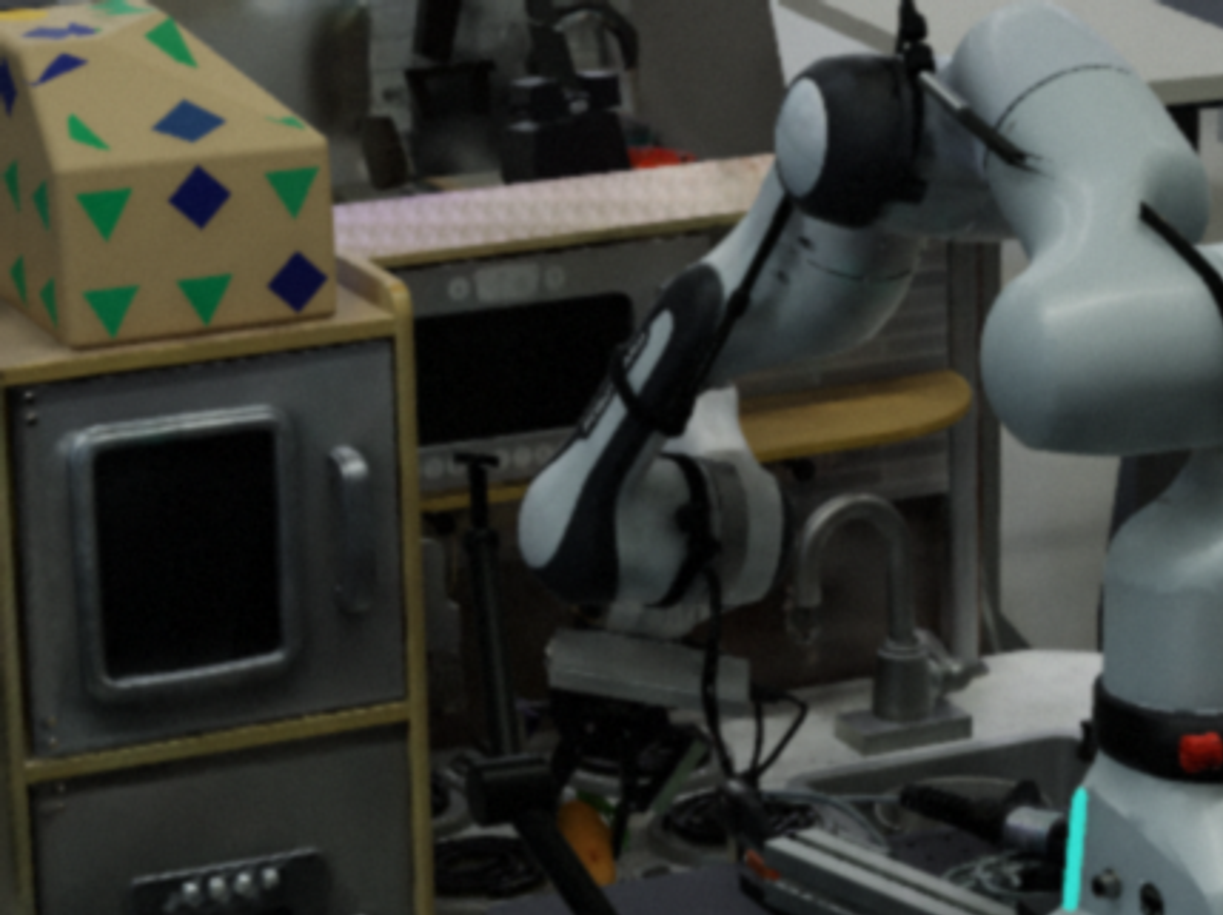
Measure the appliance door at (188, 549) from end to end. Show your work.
Real span ≈ 24.6 cm
Edge pixels: (20, 571), (395, 524)
Apparent span = √((395 - 20)² + (571 - 524)²) = 378 px
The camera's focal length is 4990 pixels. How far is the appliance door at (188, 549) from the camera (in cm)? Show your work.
Depth = focal length × real span / apparent span = 4990 × 24.6 / 378 = 324.7 cm
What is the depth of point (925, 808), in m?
3.077
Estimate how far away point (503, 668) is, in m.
2.696
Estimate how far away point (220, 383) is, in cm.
311.2
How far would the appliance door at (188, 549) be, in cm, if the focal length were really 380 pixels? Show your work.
Depth = focal length × real span / apparent span = 380 × 24.6 / 378 = 24.7 cm
